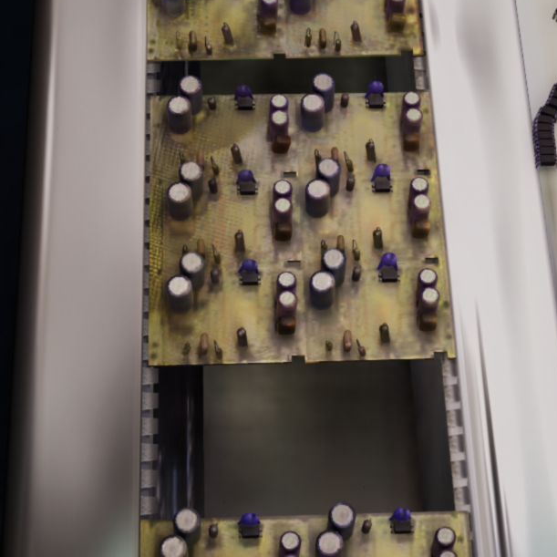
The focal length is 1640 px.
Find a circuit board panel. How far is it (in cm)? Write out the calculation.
Position in the image: (196, 179)
Edges: (149, 222), (441, 214)
Span in the image = sqrt((441 - 149)^2 + (222 - 214)^2) = 292 px
True span: about 14.4 cm
Distance from the camera = focal length * true span / span in the image = 1640 * 14.4 / 292 = 80.9 cm
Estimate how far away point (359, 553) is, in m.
0.723
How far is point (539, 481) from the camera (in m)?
0.744
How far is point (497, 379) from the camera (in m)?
0.769
